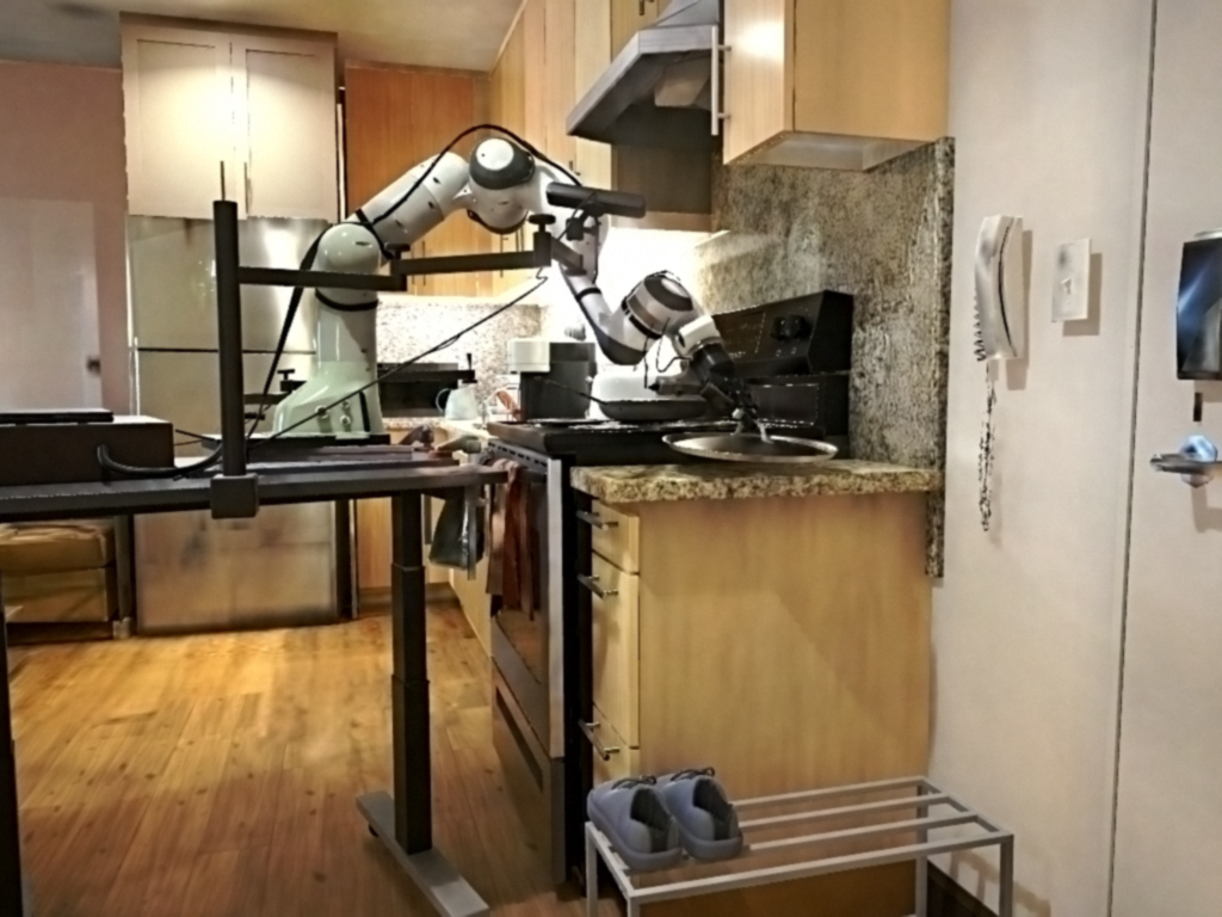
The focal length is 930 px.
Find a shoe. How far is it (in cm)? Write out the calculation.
Pixel: (649, 841)
Endpoints: (608, 839), (668, 810)
Size in pixels = √((668 − 608)² + (839 − 810)²) = 67 px
True size ≈ 10.2 cm
Depth = focal length × true size / size in pixels = 930 × 10.2 / 67 = 141.6 cm
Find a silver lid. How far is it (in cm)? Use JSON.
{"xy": [804, 447], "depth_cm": 164.6}
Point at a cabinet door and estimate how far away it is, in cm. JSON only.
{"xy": [769, 30], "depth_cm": 160.5}
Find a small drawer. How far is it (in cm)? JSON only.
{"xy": [622, 542], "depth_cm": 159.5}
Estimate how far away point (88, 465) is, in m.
1.411
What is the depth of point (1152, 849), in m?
1.270
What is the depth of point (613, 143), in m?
2.512
